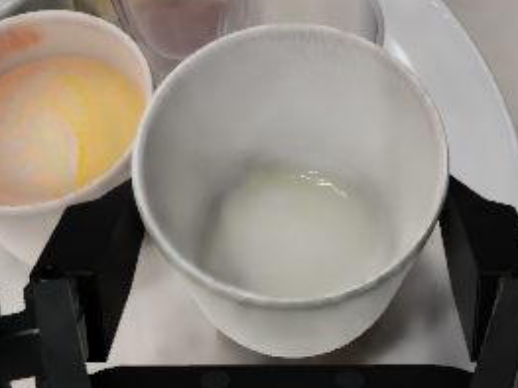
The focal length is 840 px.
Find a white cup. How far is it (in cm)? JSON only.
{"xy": [322, 192], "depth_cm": 25.3}
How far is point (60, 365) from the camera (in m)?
0.12
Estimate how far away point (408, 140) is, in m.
0.21
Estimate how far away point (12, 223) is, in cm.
24.1
